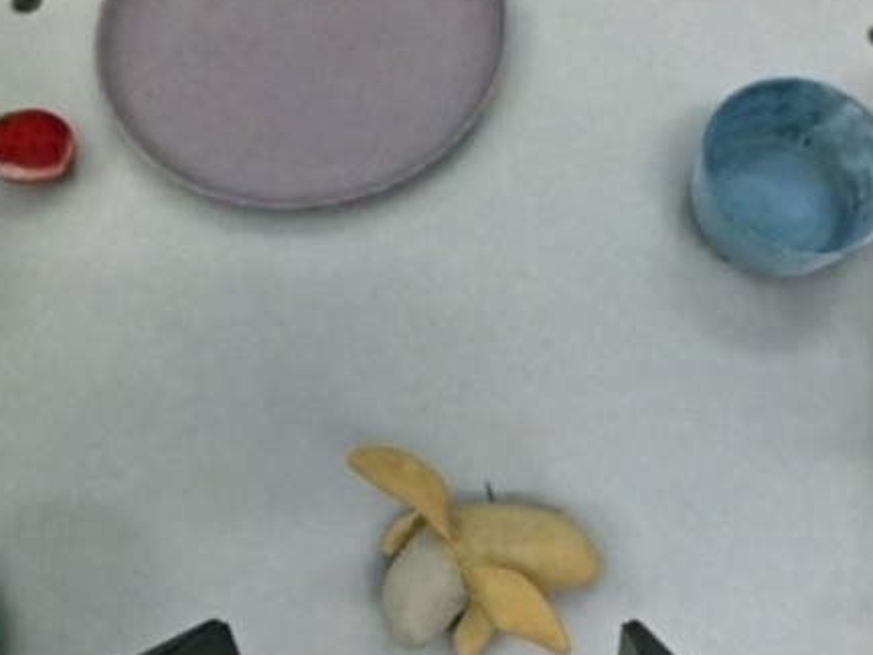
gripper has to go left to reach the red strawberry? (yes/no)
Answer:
yes
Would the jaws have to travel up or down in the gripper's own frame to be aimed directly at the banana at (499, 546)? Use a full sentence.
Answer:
In gripper coordinates, the vertical direction toward the banana at (499, 546) is down.
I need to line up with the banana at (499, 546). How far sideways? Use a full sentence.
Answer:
Laterally, the banana lies away from the gripper tips by 0.4 cm right.
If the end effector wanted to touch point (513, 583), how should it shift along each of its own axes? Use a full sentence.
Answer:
The TCP reaches point (513, 583) after a tool-frame translation of 1.1 cm right, 16.5 cm down and 12.5 cm forward.
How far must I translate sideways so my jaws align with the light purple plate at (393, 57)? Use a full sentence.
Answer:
The arm's lateral step to align the jaws with the light purple plate at (393, 57) is 7.2 cm left.
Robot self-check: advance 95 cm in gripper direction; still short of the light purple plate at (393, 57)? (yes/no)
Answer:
no
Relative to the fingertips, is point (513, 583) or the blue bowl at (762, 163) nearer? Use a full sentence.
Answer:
Weighing point (513, 583) against the blue bowl, the one closer to the hand is point (513, 583).
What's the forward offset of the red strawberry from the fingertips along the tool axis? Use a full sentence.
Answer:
The approach depth from the fingertips to the red strawberry is about 30.8 cm.
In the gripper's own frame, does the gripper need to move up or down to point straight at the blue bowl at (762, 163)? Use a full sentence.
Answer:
For pointing at the blue bowl at (762, 163), the required vertical shift in the gripper's frame is down.
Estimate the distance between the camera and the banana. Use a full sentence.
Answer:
The estimated depth of the banana from the camera is 30.7 cm.
